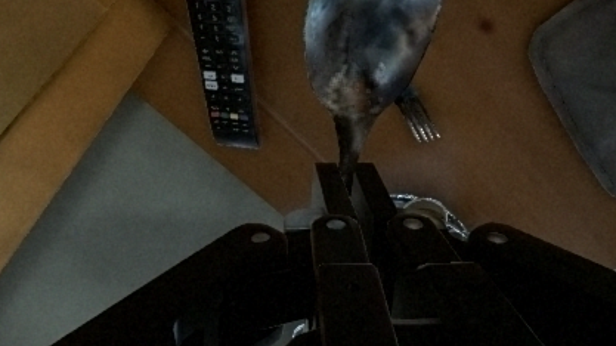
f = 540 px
How far to the side of the end effector does the black remote control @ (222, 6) lie (inches)?

left 2.0

How far to the side of the end effector does the fork @ (409, 92) lie (inches)?

right 3.9

For the tool to point directly at the black remote control, does it move up or down in the camera picture?

up

Along the gripper's pointing direction, would the fork @ (409, 92) lie beyond a 4.7 inches advance? (yes/no)

Yes.

What advance is still needed to bring the fingertips level with the black remote control (inches)?

10.1

